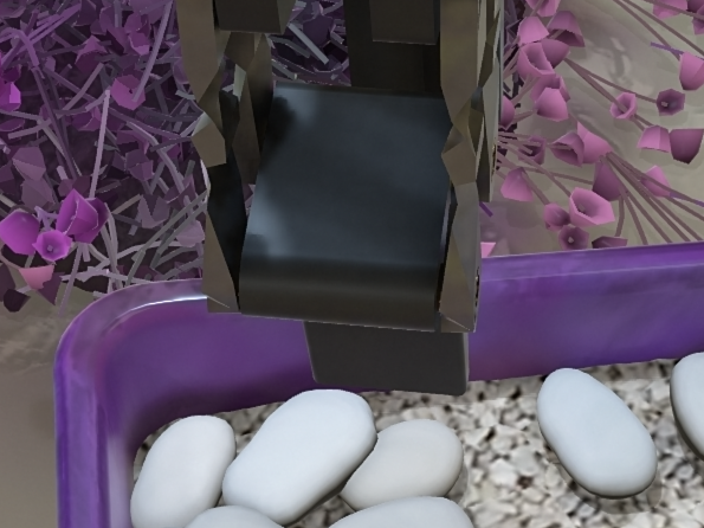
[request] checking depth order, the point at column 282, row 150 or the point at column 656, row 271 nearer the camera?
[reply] point at column 282, row 150
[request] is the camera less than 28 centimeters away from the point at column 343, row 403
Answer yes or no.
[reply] No.
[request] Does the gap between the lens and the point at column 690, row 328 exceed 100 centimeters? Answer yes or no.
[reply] No.
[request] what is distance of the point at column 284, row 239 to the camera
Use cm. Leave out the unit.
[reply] 26.6
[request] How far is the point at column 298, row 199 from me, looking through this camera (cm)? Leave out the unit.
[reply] 26.9
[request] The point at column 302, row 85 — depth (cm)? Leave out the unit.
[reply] 28.0
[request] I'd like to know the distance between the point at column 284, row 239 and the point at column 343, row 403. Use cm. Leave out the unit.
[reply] 19.5
